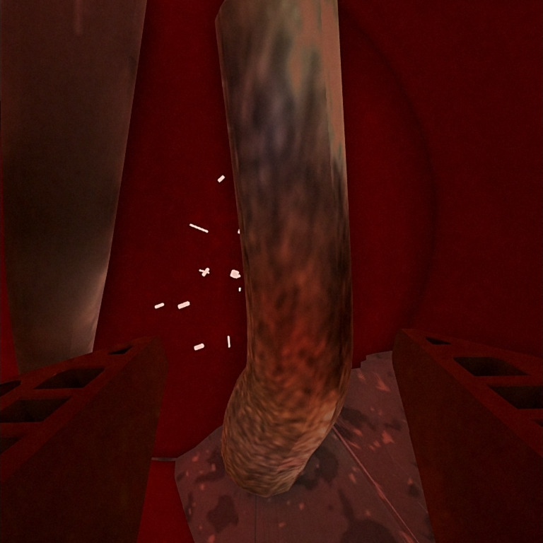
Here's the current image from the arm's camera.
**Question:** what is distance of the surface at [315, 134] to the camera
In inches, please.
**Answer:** 3.0 in

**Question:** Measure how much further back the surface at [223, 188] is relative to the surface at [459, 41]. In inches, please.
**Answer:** 1.2 in

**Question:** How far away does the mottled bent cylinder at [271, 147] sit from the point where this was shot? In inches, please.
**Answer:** 3.0 in

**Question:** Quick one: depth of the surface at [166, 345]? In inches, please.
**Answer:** 5.3 in

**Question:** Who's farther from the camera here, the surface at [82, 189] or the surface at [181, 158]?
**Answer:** the surface at [181, 158]

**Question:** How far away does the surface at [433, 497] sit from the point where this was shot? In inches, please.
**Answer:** 2.7 in

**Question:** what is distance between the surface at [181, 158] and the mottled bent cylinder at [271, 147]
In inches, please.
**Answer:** 1.8 in

